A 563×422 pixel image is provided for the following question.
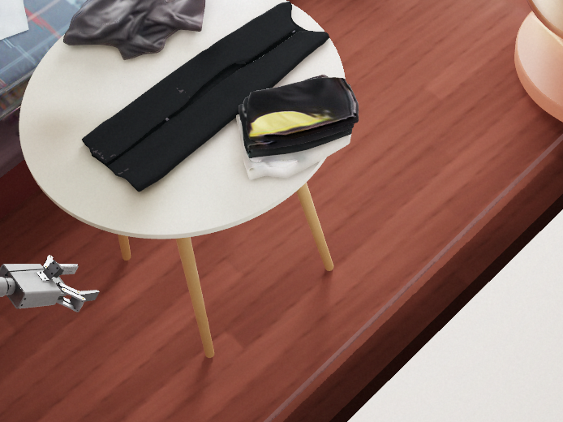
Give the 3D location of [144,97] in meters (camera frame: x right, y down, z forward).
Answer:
(-0.334, -0.277, 2.736)

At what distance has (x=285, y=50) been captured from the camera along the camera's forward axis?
2783 mm

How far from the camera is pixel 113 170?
2.623 metres

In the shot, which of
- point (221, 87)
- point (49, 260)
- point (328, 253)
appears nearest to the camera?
point (49, 260)

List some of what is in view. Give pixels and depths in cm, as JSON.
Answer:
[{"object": "folded black garment", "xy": [337, 135], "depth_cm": 256.3}, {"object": "grey shirt", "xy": [147, 12], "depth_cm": 287.7}, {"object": "folded black shirt", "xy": [254, 144], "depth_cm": 254.3}]

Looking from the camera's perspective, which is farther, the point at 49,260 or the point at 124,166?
the point at 124,166

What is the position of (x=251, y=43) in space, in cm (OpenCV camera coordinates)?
(-7.6, -42.1, 280.8)

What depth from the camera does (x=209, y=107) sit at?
2705mm

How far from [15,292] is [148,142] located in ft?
1.844

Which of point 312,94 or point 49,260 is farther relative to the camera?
point 312,94

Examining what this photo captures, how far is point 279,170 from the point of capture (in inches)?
100.38

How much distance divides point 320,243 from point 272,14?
68.9 cm

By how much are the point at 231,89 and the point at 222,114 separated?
8.4cm

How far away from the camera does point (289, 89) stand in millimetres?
2602

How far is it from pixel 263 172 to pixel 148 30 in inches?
21.92

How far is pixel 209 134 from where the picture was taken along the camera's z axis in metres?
2.648

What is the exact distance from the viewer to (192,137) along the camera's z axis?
8.694 ft

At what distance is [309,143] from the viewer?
2558 millimetres
